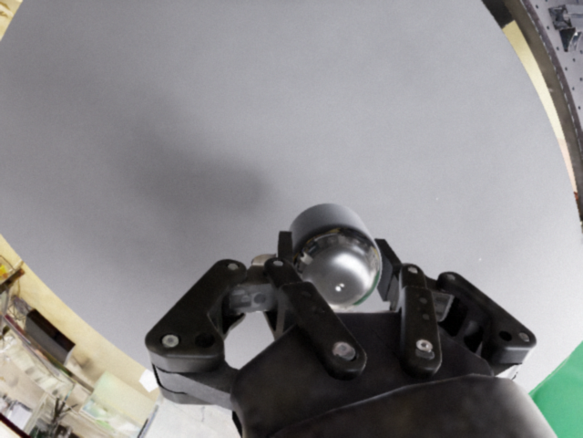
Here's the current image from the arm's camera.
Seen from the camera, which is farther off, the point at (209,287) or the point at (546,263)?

the point at (546,263)

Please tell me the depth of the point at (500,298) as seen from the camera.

356 mm

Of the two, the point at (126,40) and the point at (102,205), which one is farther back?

the point at (102,205)

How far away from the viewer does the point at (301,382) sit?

67 mm

